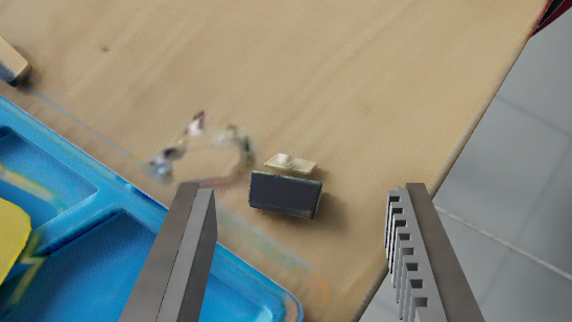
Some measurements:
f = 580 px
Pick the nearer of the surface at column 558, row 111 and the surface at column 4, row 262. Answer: surface at column 4, row 262
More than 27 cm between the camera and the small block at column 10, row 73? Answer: No
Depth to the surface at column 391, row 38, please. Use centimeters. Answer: 14.8
